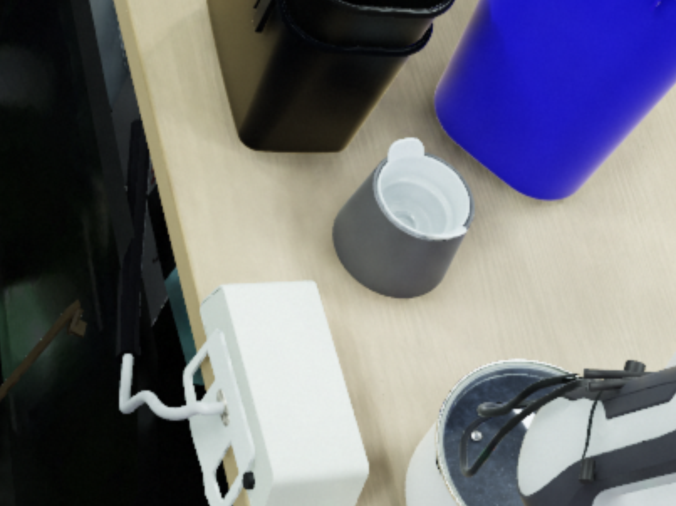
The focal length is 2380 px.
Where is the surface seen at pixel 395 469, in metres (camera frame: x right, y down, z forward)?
(0.043, 0.164, 1.793)

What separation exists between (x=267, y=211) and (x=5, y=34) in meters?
0.720

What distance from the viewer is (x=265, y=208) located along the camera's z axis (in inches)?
74.26

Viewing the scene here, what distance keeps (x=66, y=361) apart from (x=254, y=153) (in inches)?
19.69

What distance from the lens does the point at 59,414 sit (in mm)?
2333

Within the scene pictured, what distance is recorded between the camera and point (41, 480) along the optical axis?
2.355 m

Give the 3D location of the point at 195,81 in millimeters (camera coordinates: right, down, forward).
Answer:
(-116, -139, 1932)

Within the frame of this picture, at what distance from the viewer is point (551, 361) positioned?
1.902 metres

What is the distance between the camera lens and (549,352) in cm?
190.6

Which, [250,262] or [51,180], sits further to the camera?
[51,180]

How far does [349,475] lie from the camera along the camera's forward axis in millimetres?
1713

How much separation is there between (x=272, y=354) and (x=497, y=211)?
0.308 meters

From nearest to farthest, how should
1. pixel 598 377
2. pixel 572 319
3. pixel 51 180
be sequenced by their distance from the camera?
pixel 598 377 → pixel 572 319 → pixel 51 180

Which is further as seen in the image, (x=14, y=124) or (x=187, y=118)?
(x=14, y=124)

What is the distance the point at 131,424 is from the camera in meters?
2.228

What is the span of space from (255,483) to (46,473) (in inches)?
26.31

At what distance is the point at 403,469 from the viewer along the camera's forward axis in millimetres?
1796
